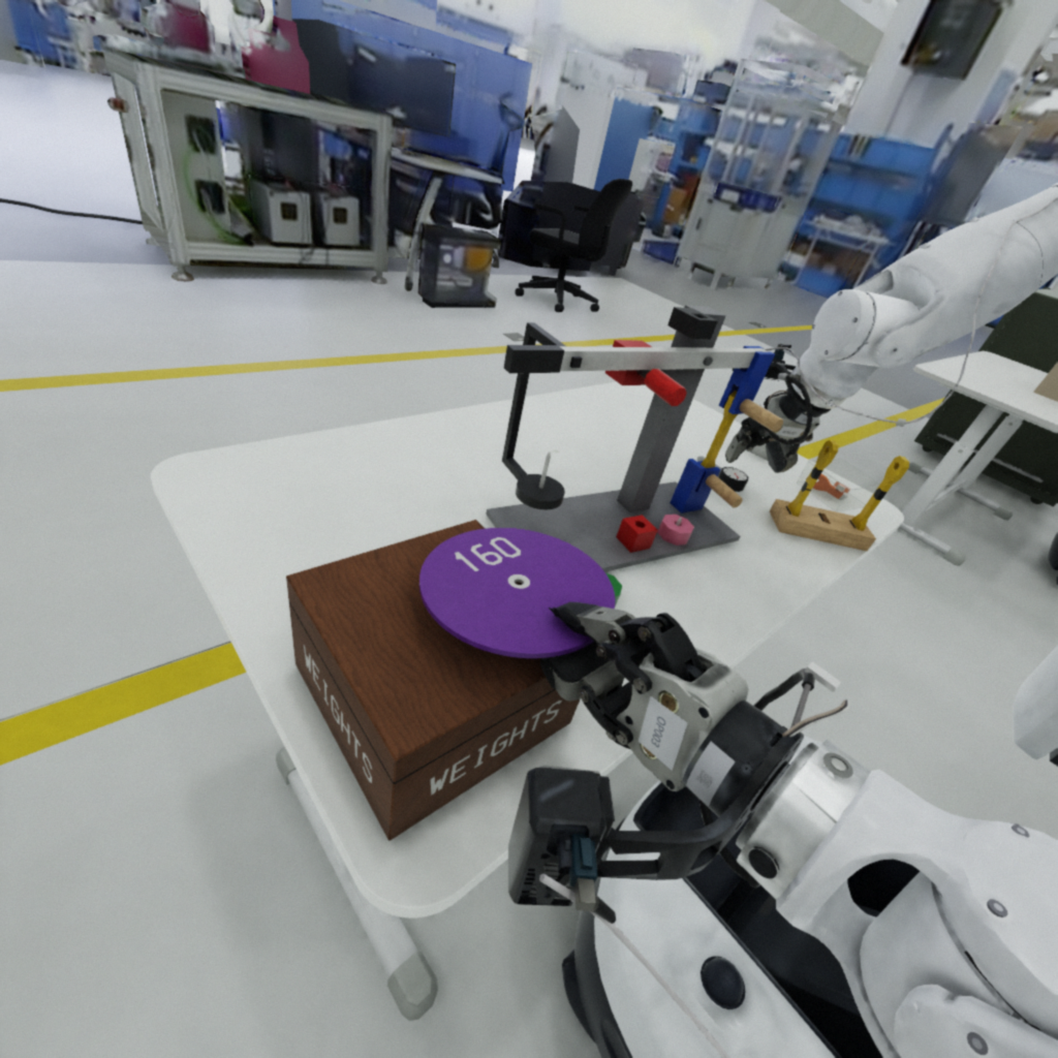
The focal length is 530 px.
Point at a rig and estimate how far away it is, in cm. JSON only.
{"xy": [600, 527], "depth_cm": 69.0}
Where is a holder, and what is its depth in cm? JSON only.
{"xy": [820, 530], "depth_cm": 77.8}
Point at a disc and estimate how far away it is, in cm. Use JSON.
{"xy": [449, 581], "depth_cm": 37.1}
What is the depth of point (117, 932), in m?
0.813
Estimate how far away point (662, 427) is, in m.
0.656
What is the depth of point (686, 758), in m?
0.284
